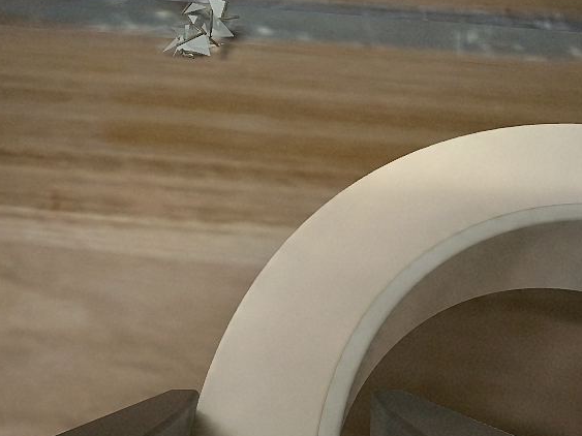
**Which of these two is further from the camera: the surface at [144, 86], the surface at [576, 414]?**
surface at [144, 86]

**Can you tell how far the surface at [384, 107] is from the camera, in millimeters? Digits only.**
177

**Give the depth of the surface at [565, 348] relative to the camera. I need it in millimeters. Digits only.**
142

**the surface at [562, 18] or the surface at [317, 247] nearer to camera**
surface at [317, 247]

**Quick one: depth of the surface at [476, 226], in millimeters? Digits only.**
97

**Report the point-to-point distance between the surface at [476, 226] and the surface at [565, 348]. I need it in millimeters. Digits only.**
62

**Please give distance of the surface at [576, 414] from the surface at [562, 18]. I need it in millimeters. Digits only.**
120

